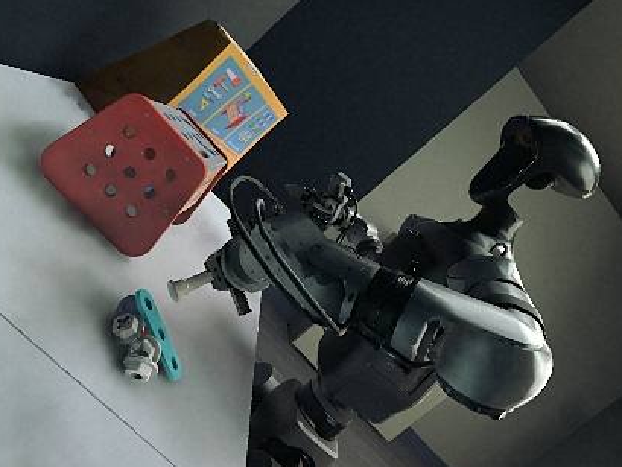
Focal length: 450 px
camera distance difference the toy workbench at [166, 154] vs the white nut at [140, 365] - 15.0 centimeters
Euclidean the teal strip at [151, 326]–the toy workbench at [166, 154] - 22.0 centimeters
the white toy fastener at [181, 291] vs the teal strip at [151, 326] closest - The teal strip
